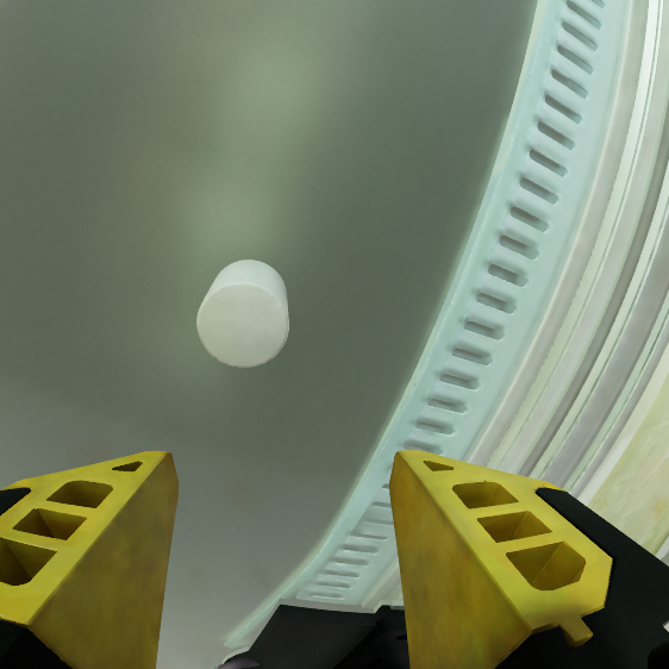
In which direction and by how much should the end effector translate sideways to align with the small white cylinder? Tell me briefly.
Just about 0.7 cm left.
What's the distance from the claw tips to the surface at (208, 301)? Tell me briefly.
Roughly 4.6 cm.
Distance the end effector must still advance to draw level with the small white cylinder? Tell me briefly.
Estimated 2.6 cm.
Side offset from my fingertips to the surface at (604, 377)? Tell me briefly.
For the surface at (604, 377): 14.3 cm right.
Is the gripper going to be short of the surface at (604, 377) even after moving 9.7 cm in the direction it points? True or false?
false
Homework: in the wrist camera image, how far above or below the gripper axis is the small white cylinder? Tell me briefly.
2.4 cm up.
